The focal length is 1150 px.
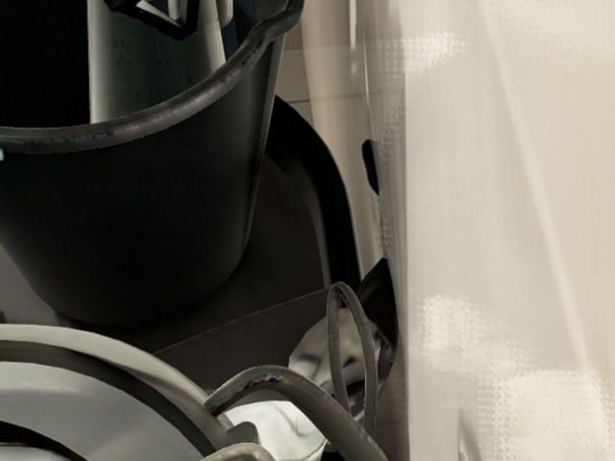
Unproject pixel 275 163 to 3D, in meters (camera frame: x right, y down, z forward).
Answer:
(-0.026, -0.054, 0.934)

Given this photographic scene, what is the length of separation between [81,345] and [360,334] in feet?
0.41

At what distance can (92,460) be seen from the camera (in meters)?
0.33

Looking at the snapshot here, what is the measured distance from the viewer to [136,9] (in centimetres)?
65.3

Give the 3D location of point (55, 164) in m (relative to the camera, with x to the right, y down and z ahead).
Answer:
(-0.142, -0.037, 0.650)

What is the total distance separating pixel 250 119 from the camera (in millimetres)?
735

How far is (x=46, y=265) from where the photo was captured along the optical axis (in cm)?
77.4

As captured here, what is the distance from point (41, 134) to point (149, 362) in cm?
29.7

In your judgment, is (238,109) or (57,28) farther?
(57,28)

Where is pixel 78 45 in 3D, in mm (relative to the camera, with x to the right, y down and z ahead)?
(-174, -140, 874)

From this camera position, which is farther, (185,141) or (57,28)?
(57,28)

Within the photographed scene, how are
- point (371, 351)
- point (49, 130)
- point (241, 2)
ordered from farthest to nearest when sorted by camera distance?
point (241, 2)
point (49, 130)
point (371, 351)

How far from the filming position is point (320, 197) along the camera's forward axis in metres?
0.86

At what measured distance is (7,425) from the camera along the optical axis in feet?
1.11

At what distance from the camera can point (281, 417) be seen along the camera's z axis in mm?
689

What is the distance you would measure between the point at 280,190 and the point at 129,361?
0.58 meters

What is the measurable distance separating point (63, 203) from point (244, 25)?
0.621 ft

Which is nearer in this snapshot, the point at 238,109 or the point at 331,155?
the point at 238,109

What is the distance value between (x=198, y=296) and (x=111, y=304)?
6.6 centimetres

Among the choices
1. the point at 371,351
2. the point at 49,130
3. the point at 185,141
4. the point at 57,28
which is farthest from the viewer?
the point at 57,28

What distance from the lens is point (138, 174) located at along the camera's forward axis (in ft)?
2.21

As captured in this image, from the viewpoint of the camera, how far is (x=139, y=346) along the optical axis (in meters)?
0.84
